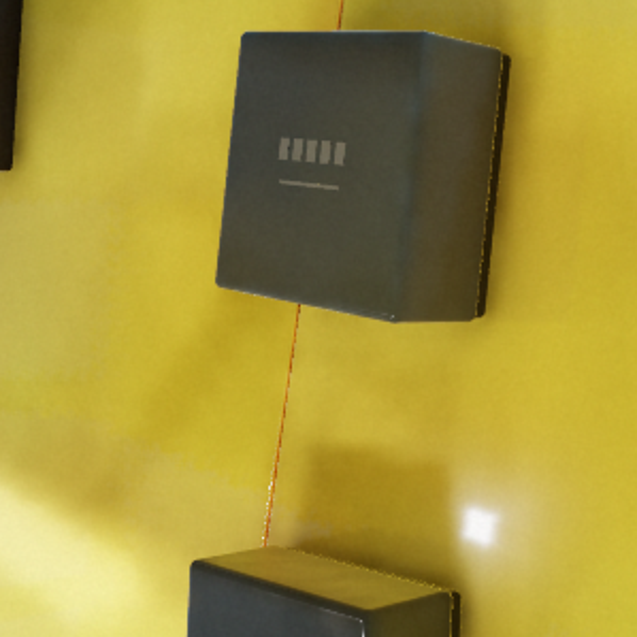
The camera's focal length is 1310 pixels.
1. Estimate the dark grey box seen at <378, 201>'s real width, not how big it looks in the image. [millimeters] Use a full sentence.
The dark grey box seen at <378, 201> is approximately 120 millimetres in width.
